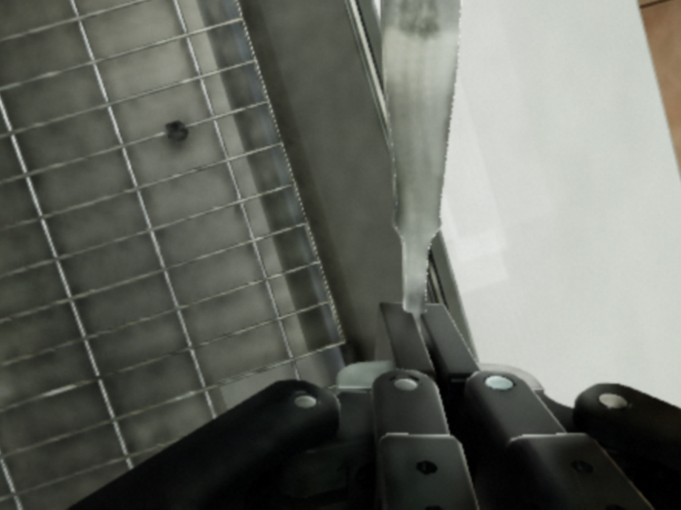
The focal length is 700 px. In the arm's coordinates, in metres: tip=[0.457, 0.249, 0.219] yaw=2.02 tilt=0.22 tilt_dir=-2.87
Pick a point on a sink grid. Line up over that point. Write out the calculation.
Sink grid: pixel (174, 134)
Going straight down, the gripper lands at: (313, 235)
Offset right in the picture ≈ -0.090 m
Offset up in the picture ≈ 0.062 m
Picture right, in the arm's axes = (cos(yaw), sin(yaw)) = (cos(2.02), sin(2.02)) = (-0.434, 0.901)
Picture up, in the arm's axes = (-sin(yaw), cos(yaw)) = (-0.901, -0.434)
Move = offset right * picture right + offset up * picture up = -0.090 * (-0.434, 0.901) + 0.062 * (-0.901, -0.434) = (-0.017, -0.108) m
Target = tip + move = (0.457, 0.249) + (-0.017, -0.108) = (0.440, 0.141) m
Distance to move = sqrt((-0.017)^2 + (-0.108)^2) = 0.109 m
Already lined up (within 0.02 m)? 0.109 >= 0.02, so no
